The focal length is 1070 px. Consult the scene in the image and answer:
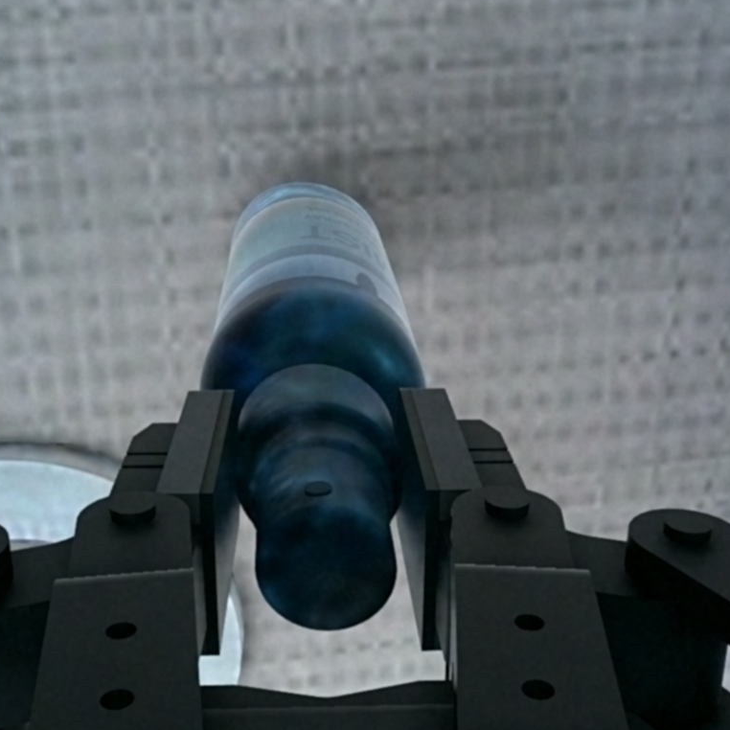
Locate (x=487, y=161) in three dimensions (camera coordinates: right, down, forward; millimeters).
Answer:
(34, -57, 300)

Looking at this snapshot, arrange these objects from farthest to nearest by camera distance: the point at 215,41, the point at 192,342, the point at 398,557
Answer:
1. the point at 398,557
2. the point at 192,342
3. the point at 215,41

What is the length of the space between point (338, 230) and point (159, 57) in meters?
0.096

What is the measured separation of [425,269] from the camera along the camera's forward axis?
30.9cm

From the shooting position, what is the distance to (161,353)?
1.027 feet

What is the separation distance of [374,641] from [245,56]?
0.187 metres

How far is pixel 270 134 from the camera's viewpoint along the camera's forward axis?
29.4 cm

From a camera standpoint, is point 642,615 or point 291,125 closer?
point 642,615

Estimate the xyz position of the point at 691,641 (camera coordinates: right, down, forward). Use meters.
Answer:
(0.034, 0.028, 0.111)

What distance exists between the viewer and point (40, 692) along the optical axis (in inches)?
3.09

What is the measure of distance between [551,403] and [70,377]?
143mm

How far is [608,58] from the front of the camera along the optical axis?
292 millimetres

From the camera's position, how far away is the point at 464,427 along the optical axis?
0.153 meters

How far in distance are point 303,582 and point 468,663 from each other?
1.98 inches

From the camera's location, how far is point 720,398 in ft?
1.077

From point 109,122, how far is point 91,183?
18mm

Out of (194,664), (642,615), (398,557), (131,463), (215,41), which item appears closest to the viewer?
(194,664)

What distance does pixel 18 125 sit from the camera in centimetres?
28.9

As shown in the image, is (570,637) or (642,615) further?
(642,615)

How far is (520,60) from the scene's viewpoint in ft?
0.955

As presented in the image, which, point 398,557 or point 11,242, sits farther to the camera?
point 398,557

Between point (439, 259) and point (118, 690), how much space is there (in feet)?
0.784

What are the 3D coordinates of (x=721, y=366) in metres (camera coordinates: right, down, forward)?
(0.108, 0.000, 0.325)
